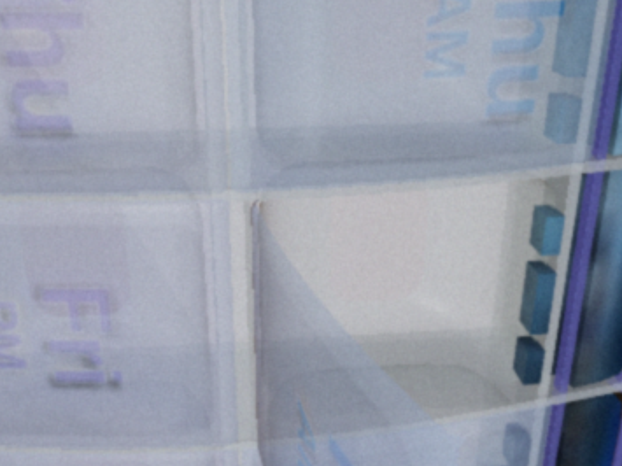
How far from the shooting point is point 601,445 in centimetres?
11.1

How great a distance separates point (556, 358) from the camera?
105 millimetres

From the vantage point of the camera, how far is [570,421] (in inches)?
4.22

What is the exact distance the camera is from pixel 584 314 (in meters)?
0.101

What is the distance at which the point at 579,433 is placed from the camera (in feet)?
0.357
